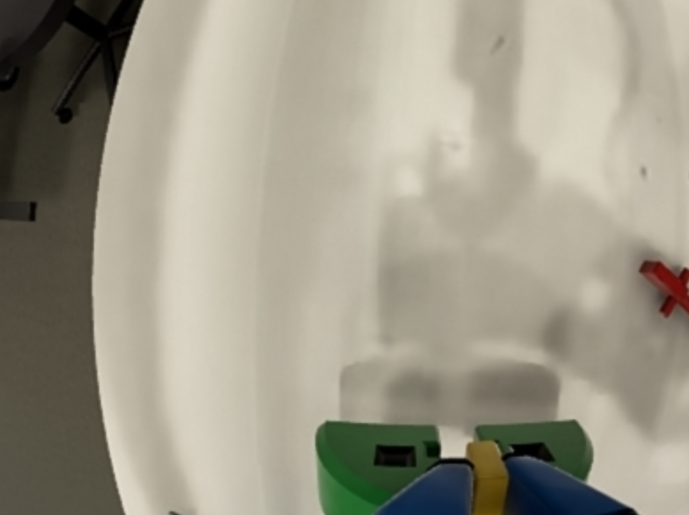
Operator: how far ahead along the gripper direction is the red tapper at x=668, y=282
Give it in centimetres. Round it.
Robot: About 5 cm, forward only.
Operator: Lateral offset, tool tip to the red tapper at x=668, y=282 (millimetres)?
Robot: Best guess: 98 mm right.
